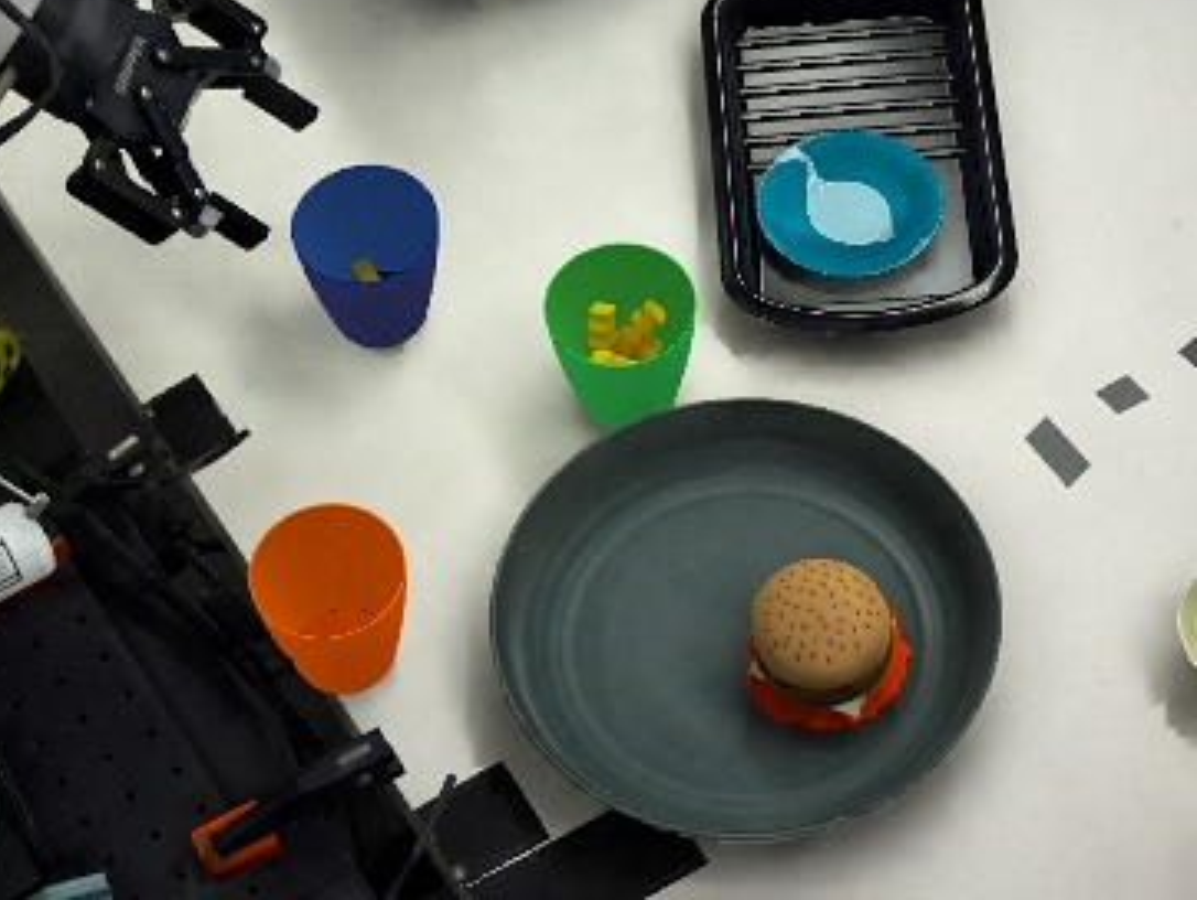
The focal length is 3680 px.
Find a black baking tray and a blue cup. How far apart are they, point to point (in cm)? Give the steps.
Black baking tray: at (778, 18), depth: about 206.4 cm
Blue cup: at (398, 306), depth: about 192.4 cm
Gap in the image plane: about 26.8 cm
Depth gap = 206.4 - 192.4 = 14.0 cm
Straight-line distance = sqrt(gap in the image plane^2 + depth gap^2) = sqrt(26.8^2 + 14.0^2) = 30.2 cm
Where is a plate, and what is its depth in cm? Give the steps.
Location: (669, 554)
Edge pixels: (489, 620), (1001, 620)
Span in the image = 1001 - 489 = 512 px
True span: about 25.0 cm
Distance = focal length * true span / span in the image = 3680 * 25.0 / 512 = 179.7 cm
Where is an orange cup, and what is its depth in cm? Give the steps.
Location: (332, 597)
Edge pixels: (327, 502), (327, 691)
Span in the image = 691 - 502 = 189 px
True span: about 9.4 cm
Distance = focal length * true span / span in the image = 3680 * 9.4 / 189 = 183.0 cm
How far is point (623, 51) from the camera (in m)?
2.070
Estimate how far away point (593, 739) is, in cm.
180.8
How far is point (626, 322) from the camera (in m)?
1.920
